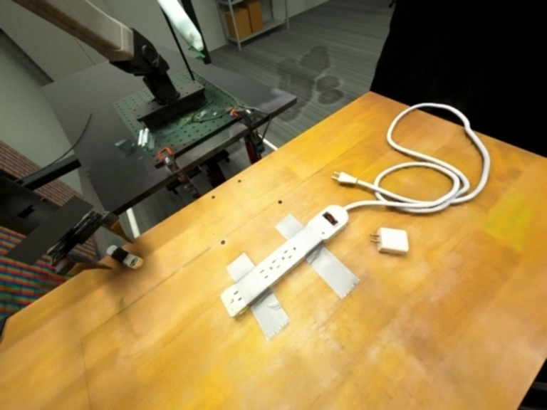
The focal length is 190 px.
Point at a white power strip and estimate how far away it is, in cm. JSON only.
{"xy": [280, 264], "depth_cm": 34.8}
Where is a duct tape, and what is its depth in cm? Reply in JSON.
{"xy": [324, 256], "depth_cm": 37.1}
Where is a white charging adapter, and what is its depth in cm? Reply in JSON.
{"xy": [392, 243], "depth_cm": 34.2}
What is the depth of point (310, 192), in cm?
46.0
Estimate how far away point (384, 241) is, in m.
0.345
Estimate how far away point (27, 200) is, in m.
0.272
